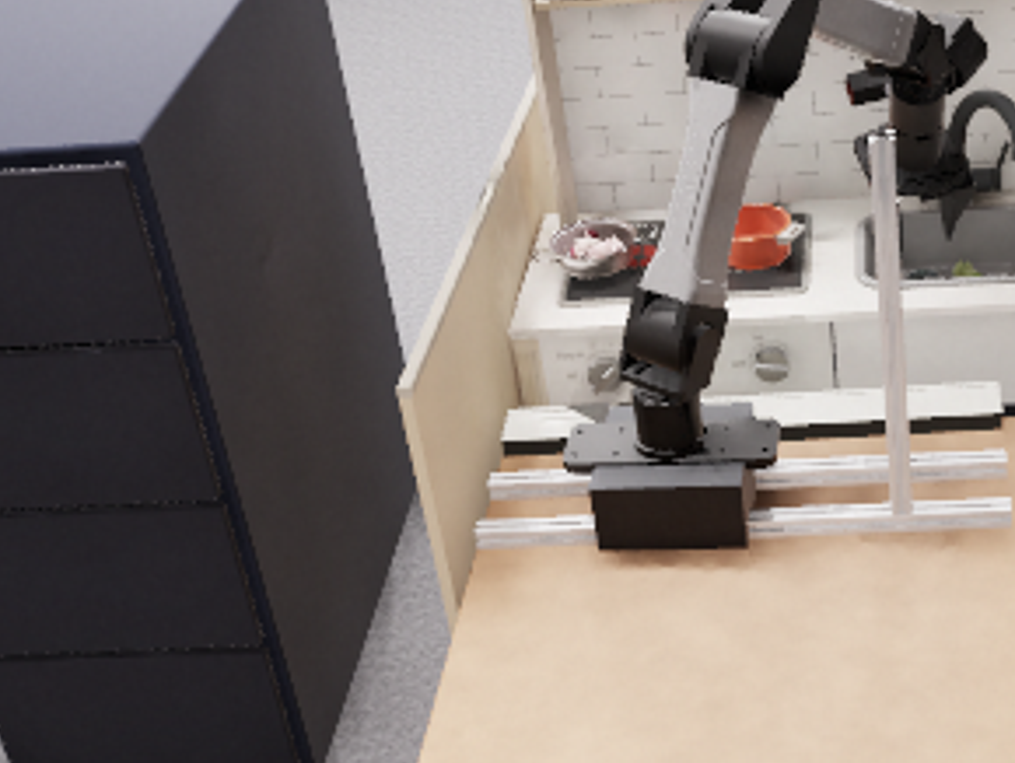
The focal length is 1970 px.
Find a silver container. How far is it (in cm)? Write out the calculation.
Position in the image: (617, 260)
Edge pixels: (549, 246), (637, 246)
Size in the image = 637 - 549 = 88 px
Real size ≈ 9.7 cm
Depth = focal length · real size / size in the image = 1970 · 9.7 / 88 = 217.1 cm
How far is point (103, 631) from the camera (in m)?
2.276
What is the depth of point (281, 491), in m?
2.327
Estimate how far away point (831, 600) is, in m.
1.745
